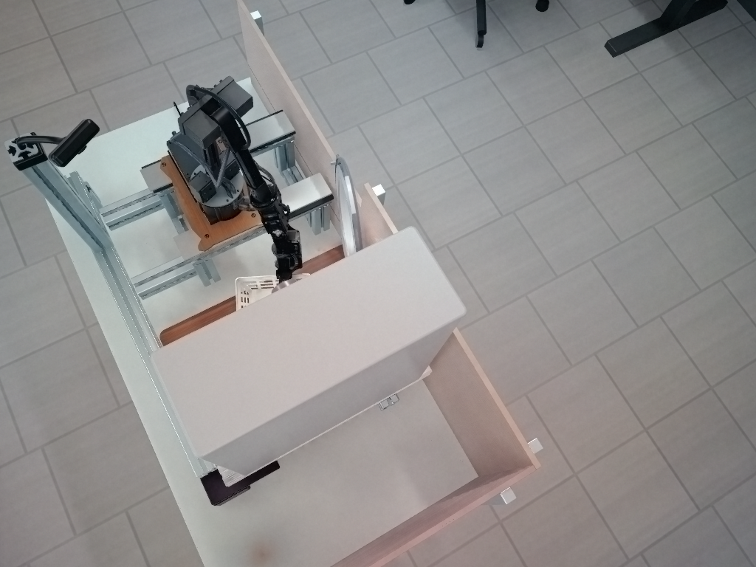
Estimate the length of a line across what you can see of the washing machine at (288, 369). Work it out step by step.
Actual span ~ 37.9 cm
Endpoints: (179, 423), (453, 289)
Span in pixels = sqrt((453 - 179)**2 + (423 - 289)**2) = 305 px
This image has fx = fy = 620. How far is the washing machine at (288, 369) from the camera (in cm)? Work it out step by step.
Distance from the camera = focal length * actual span / span in pixels = 620 * 37.9 / 305 = 77.0 cm
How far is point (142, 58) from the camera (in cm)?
250.4
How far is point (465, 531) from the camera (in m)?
1.989
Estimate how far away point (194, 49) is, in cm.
254.0
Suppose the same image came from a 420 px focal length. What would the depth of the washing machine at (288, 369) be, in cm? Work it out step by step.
Distance from the camera = focal length * actual span / span in pixels = 420 * 37.9 / 305 = 52.2 cm
